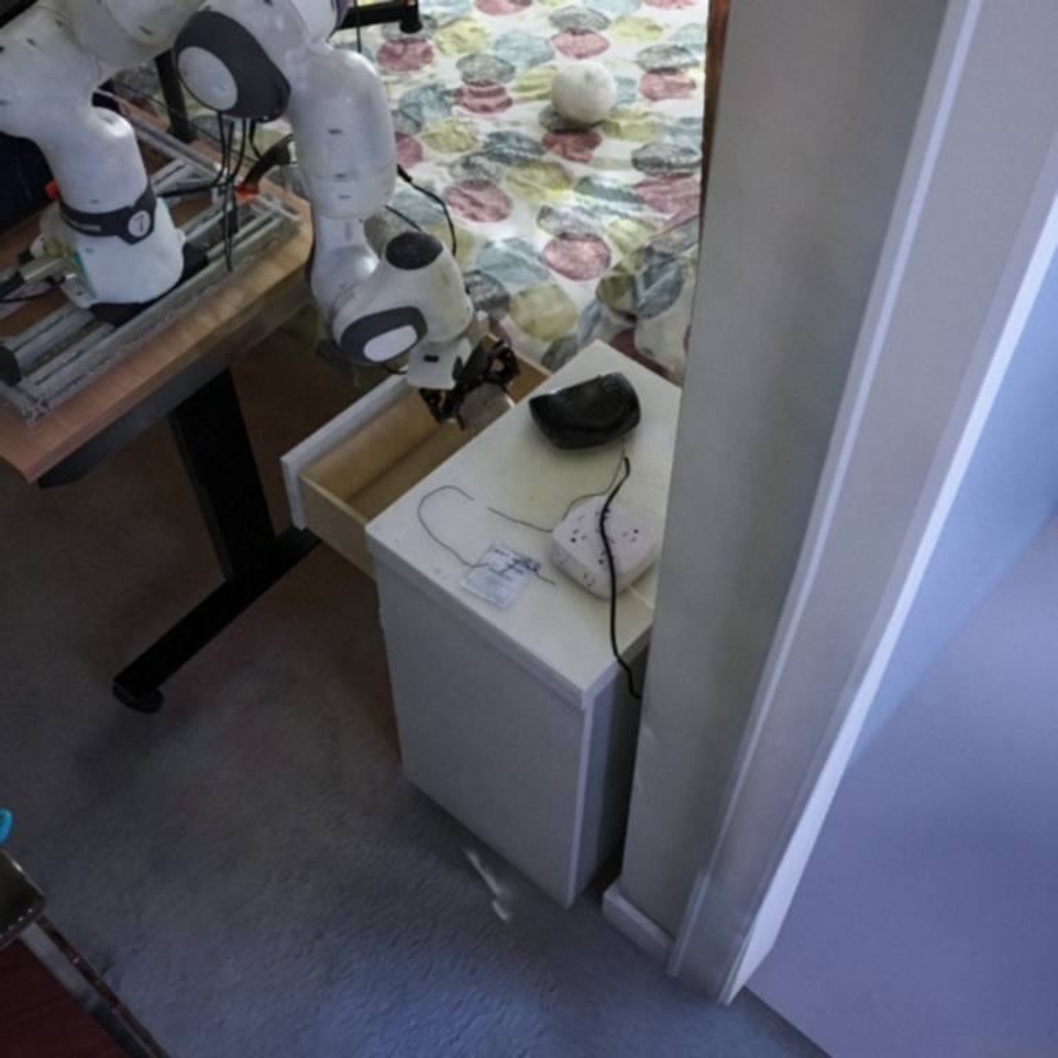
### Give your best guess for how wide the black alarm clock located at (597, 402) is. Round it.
Maybe 0.1 m.

